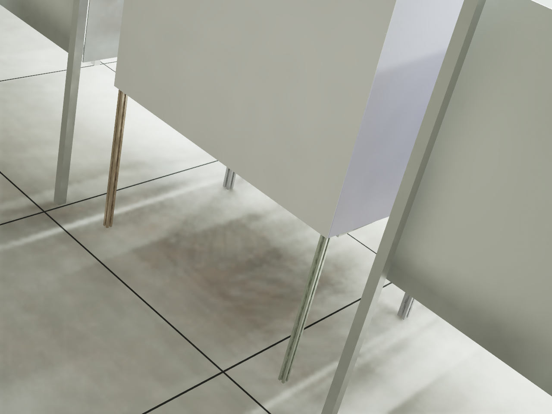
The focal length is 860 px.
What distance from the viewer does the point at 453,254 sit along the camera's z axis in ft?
8.335

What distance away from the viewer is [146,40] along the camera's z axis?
128.80 inches

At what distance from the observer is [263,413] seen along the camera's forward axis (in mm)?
3111

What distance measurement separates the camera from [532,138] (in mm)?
2272

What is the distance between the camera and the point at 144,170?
434.2cm

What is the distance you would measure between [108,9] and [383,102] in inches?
56.40

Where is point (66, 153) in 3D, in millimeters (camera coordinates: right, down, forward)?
(-925, -235, 3792)

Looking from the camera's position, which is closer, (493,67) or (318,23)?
(493,67)

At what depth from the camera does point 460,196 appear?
2.472 meters

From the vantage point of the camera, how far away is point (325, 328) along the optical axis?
3601mm

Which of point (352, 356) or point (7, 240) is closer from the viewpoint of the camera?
point (352, 356)

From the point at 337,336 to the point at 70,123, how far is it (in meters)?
1.460

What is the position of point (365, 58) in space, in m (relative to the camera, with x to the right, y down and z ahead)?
(0.266, -0.445, 2.568)

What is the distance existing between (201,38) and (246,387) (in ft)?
4.237

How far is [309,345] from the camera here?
348.8 centimetres

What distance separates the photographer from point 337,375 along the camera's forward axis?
2946mm

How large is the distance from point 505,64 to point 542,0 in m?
0.453

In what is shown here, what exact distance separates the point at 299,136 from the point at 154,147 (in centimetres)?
187.0

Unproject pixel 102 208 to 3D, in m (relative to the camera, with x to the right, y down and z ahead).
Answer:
(-0.801, 0.009, 3.979)

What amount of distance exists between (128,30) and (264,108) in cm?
75.8

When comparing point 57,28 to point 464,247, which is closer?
point 464,247

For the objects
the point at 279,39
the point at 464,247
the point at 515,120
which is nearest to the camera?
the point at 515,120

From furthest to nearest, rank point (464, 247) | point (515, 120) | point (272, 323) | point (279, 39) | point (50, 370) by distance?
1. point (272, 323)
2. point (50, 370)
3. point (279, 39)
4. point (464, 247)
5. point (515, 120)
